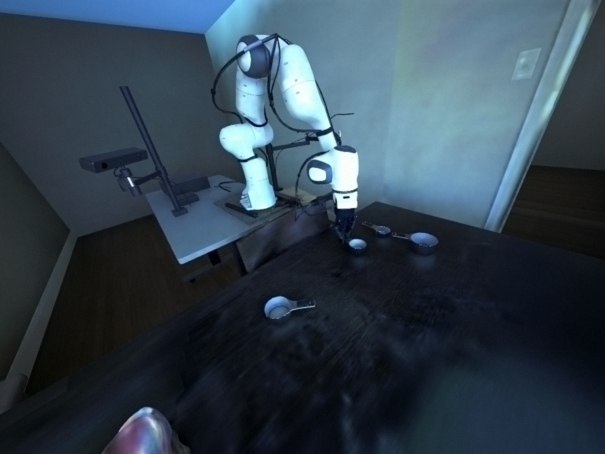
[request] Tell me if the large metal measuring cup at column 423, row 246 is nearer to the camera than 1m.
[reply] yes
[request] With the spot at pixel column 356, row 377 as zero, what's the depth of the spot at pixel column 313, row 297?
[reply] 0.192m
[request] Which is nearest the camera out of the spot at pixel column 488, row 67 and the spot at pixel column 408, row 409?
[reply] the spot at pixel column 408, row 409
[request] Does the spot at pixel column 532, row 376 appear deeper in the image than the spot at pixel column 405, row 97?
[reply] no
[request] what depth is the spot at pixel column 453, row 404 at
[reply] 0.370m
